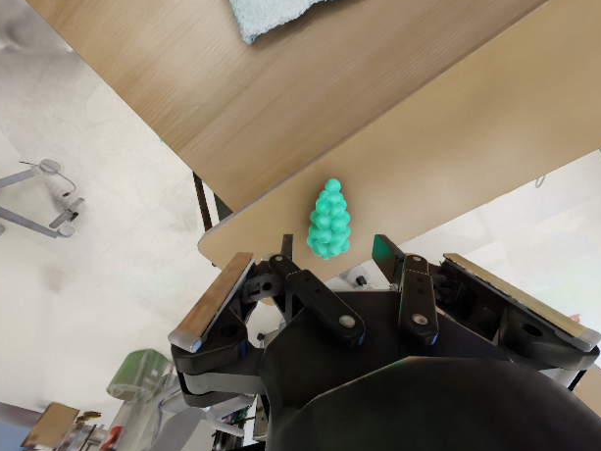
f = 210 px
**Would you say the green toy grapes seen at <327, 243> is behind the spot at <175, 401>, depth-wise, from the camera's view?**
no

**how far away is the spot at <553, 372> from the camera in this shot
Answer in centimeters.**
roughly 7 centimeters

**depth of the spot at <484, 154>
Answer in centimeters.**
roughly 20 centimeters

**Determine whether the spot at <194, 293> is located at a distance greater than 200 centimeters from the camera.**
no

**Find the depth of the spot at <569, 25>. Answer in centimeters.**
roughly 15 centimeters

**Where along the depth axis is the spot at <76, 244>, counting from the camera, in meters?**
roughly 1.23 meters

